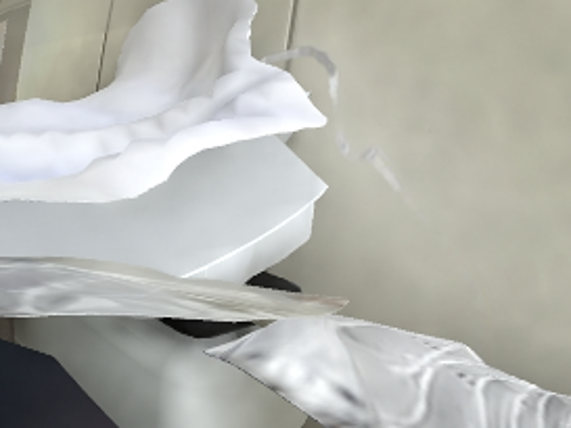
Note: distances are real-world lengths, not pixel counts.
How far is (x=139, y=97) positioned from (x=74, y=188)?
0.203m

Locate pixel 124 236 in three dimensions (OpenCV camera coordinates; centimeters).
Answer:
(-8.5, 1.2, 24.9)

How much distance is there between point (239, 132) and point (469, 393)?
138 mm

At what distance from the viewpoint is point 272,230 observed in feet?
0.755

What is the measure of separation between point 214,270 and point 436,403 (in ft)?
0.351

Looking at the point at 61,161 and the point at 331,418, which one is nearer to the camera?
the point at 331,418

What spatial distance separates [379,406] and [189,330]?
0.383 feet

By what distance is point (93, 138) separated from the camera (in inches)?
11.62

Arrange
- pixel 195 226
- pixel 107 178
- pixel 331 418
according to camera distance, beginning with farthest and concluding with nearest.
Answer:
pixel 195 226 → pixel 107 178 → pixel 331 418

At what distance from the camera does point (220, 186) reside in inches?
11.13

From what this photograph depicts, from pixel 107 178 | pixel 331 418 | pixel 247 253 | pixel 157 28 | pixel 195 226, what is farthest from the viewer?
pixel 157 28

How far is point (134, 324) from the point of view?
0.257 meters

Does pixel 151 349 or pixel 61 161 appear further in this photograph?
pixel 61 161

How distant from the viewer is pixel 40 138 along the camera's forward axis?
29.3 centimetres

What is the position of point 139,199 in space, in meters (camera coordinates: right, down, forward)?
(-0.095, -0.009, 0.309)

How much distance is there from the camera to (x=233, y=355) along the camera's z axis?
0.165 metres

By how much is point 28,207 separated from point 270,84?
0.183 metres

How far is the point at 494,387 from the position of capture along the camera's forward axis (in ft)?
0.532

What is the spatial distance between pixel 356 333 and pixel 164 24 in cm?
33.4

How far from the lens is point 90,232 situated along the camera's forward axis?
260mm

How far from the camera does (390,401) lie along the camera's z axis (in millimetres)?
160

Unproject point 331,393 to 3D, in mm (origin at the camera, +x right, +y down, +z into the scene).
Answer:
(16, 60, 156)

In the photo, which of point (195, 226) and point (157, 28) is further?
point (157, 28)
